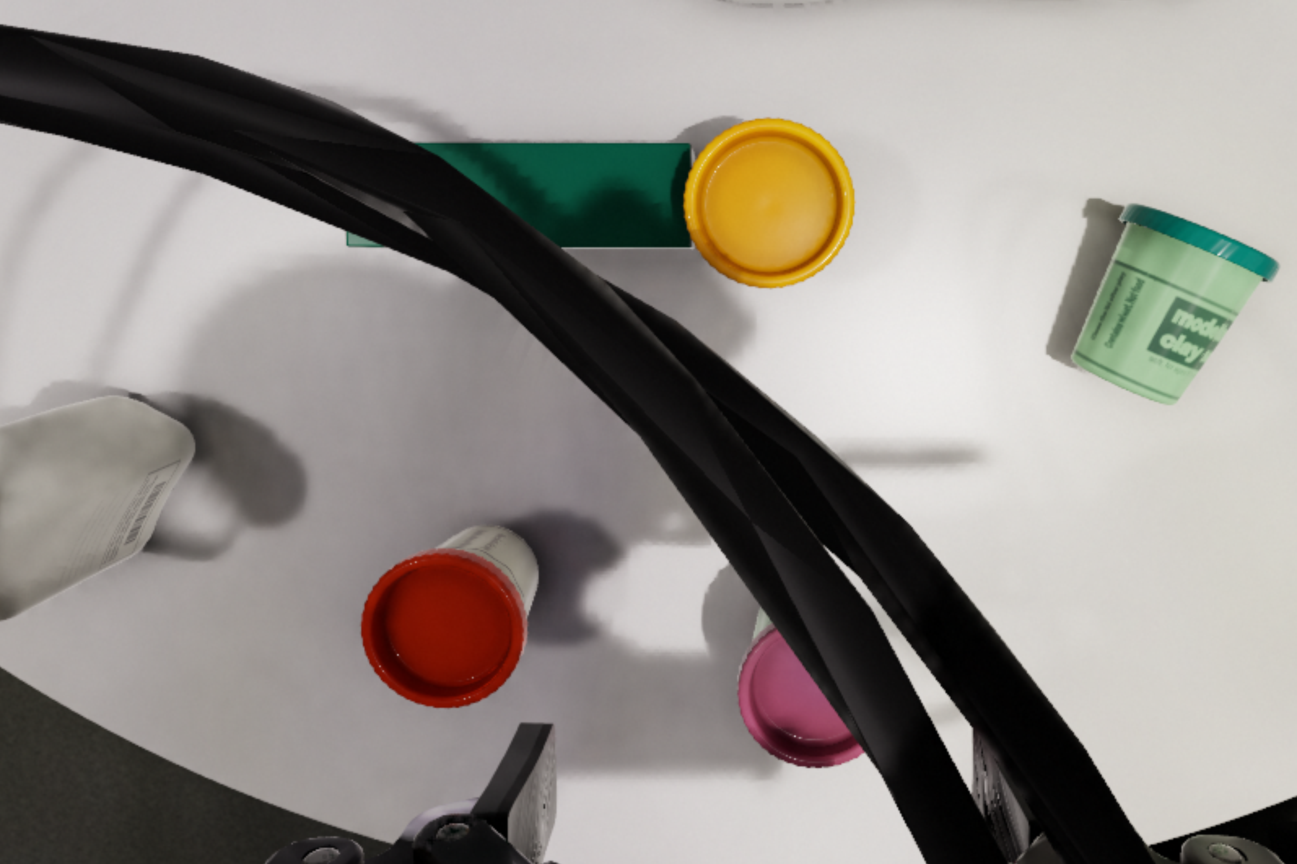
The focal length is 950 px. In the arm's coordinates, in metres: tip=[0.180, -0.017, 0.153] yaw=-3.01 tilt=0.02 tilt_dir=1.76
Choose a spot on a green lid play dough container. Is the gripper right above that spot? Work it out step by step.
Green lid play dough container: pixel (1188, 309)
Spot straight below the gripper: (749, 541)
Offset right in the picture ≈ 0.137 m
Offset up in the picture ≈ 0.088 m
Picture right, in the arm's axes = (cos(yaw), sin(yaw)) = (cos(-3.01), sin(-3.01)) = (-0.991, -0.131)
Picture up, in the arm's axes = (-sin(yaw), cos(yaw)) = (0.131, -0.991)
Move = offset right × picture right + offset up × picture up = 0.137 × (-0.991, -0.131) + 0.088 × (0.131, -0.991) = (-0.124, -0.105) m
New position = tip + move = (0.180, -0.017) + (-0.124, -0.105) = (0.056, -0.122) m
Length of the move = √((-0.124)² + (-0.105)²) = 0.162 m
Lined up (within 0.02 m)? 0.162 ≥ 0.02, so no
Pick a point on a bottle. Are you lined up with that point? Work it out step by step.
Bottle: pixel (77, 462)
Spot straight below the gripper: (749, 541)
Offset right in the picture ≈ -0.203 m
Offset up in the picture ≈ 0.044 m
Picture right, in the arm's axes = (cos(yaw), sin(yaw)) = (cos(-3.01), sin(-3.01)) = (-0.991, -0.131)
Picture up, in the arm's axes = (-sin(yaw), cos(yaw)) = (0.131, -0.991)
Move = offset right × picture right + offset up × picture up = -0.203 × (-0.991, -0.131) + 0.044 × (0.131, -0.991) = (0.207, -0.017) m
New position = tip + move = (0.180, -0.017) + (0.207, -0.017) = (0.387, -0.034) m
Length of the move = √(0.207² + (-0.017)²) = 0.208 m
Lined up (within 0.02 m)? 0.208 ≥ 0.02, so no
